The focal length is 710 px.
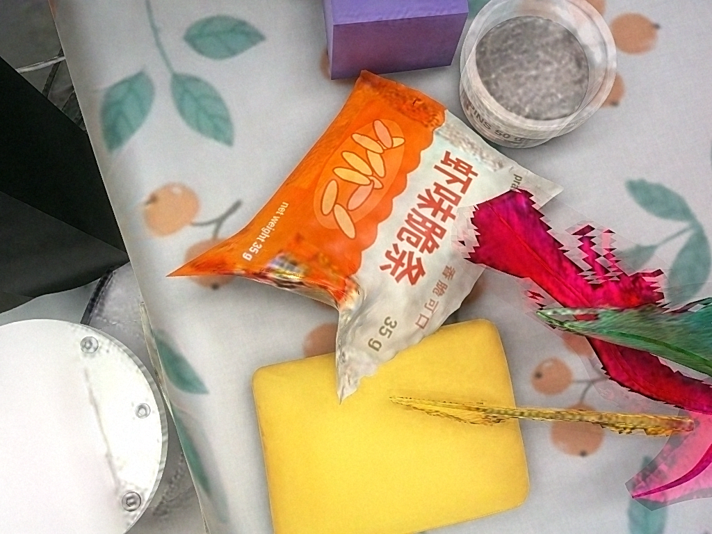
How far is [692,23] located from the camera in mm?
311

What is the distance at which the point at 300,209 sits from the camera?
25.9 centimetres

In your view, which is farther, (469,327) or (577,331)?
(469,327)

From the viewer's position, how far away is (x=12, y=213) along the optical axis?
54.8 centimetres

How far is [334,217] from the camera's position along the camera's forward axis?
0.841 feet

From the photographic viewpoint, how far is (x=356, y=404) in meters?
0.255

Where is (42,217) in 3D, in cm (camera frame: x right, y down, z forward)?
(-25.8, -4.0, 58.2)

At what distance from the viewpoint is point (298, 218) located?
25.6cm

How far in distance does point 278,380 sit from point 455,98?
141 mm

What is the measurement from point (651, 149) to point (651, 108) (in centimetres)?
1.8

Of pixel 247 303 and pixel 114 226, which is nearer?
pixel 247 303

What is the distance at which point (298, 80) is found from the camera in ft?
0.991

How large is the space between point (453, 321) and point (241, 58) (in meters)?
0.143

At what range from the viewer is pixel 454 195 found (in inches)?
10.61

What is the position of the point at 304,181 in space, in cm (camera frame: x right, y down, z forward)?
(-2.0, -3.2, 26.9)

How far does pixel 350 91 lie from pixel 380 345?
4.51 inches

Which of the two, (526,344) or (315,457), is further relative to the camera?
(526,344)

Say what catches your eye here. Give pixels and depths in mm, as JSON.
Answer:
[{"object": "colourful decoration", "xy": [619, 348], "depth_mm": 235}]
